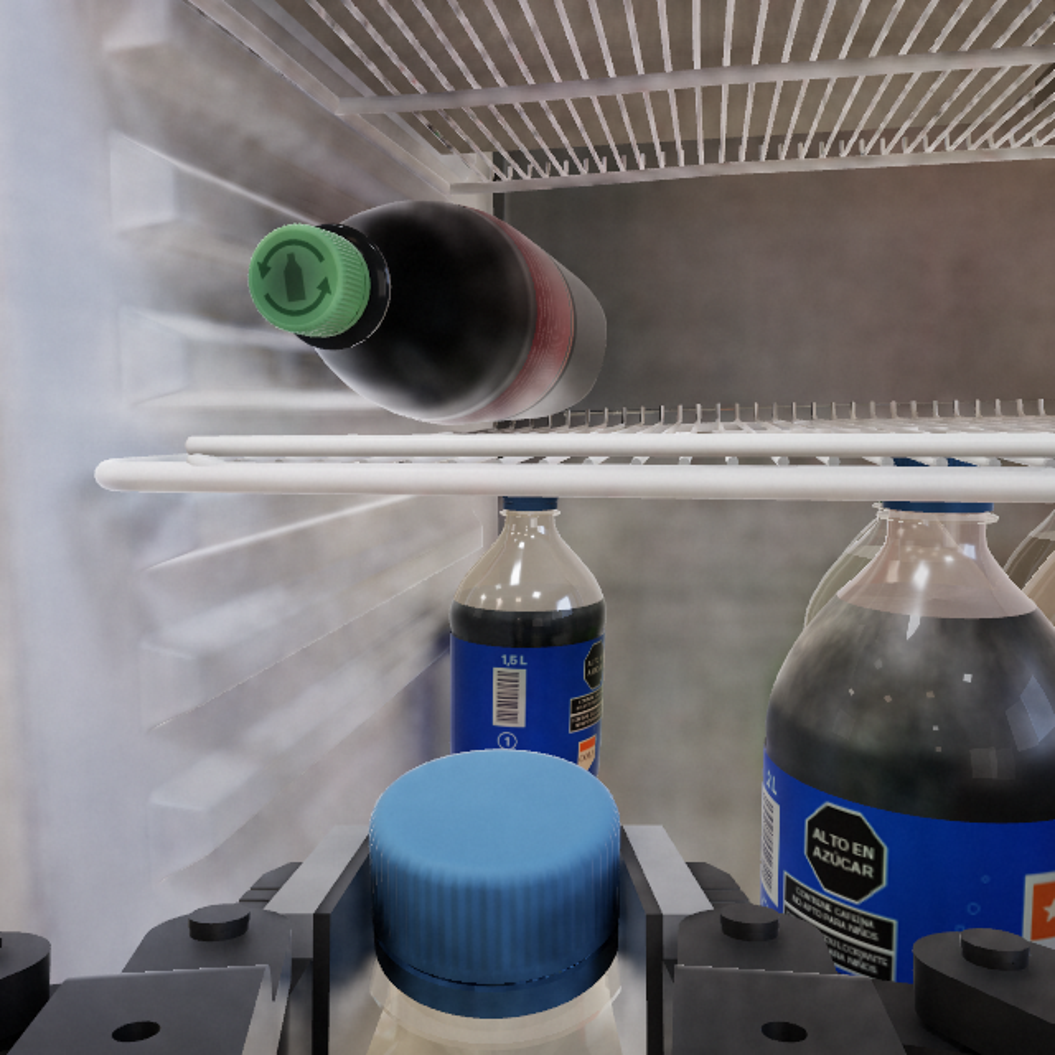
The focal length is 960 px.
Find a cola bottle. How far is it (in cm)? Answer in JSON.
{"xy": [501, 648], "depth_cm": 48.4}
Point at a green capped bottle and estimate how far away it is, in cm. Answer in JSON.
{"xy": [436, 295], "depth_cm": 30.0}
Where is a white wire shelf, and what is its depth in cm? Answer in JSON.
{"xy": [249, 467], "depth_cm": 22.0}
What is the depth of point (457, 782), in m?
0.116
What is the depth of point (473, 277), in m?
0.315
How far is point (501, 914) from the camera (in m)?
0.099
